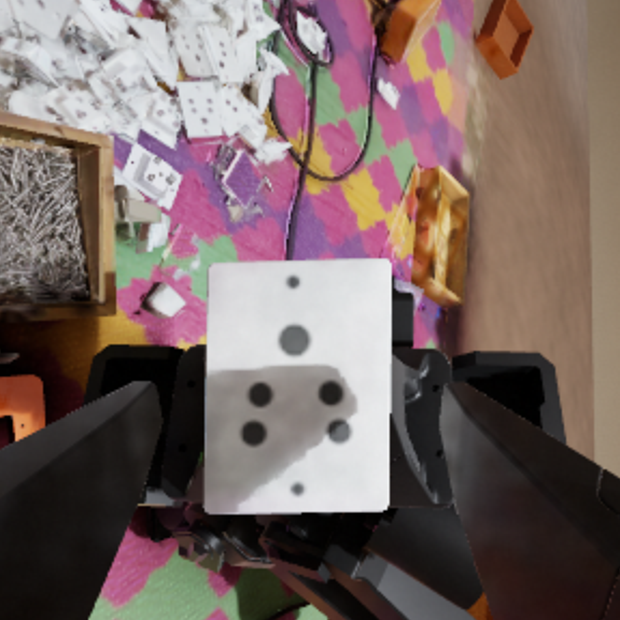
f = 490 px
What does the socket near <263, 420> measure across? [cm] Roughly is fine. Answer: ~4 centimeters
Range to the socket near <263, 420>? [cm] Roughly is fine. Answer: ~11 centimeters
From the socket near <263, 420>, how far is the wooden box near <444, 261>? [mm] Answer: ~919 millimeters
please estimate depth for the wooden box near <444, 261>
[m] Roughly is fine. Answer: ~0.98 meters
